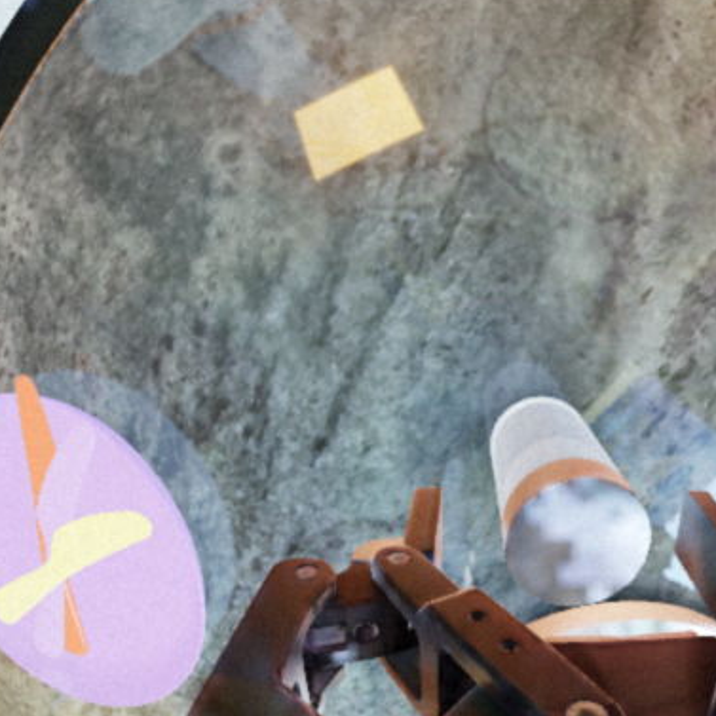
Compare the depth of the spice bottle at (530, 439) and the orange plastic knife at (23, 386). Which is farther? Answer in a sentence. Between the spice bottle at (530, 439) and the orange plastic knife at (23, 386), the object deeper in the scene is the orange plastic knife.
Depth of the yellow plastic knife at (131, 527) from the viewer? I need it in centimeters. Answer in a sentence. The image puts the yellow plastic knife at (131, 527) at a depth of 23.0 cm.
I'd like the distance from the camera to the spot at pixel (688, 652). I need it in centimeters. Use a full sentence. The distance between the camera and the spot at pixel (688, 652) comes out to 7.8 cm.
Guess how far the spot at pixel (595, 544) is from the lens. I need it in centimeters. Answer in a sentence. The distance from the camera to the spot at pixel (595, 544) is 14.8 cm.
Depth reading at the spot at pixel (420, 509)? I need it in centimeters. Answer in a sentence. Relative to the camera, the spot at pixel (420, 509) sits at a depth of 14.2 cm.
